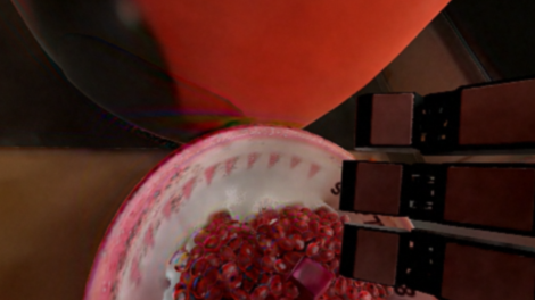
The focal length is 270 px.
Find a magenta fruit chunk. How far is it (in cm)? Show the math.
Location: (309, 283)
Edge pixels: (293, 269), (324, 293)
Apparent size = sqrt((324 - 293)^2 + (293 - 269)^2) = 39 px
True size: about 2.1 cm
Distance = focal length * true size / apparent size = 270 * 2.1 / 39 = 14.5 cm
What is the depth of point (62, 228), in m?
0.134
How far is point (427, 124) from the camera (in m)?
0.129
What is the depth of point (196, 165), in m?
0.129
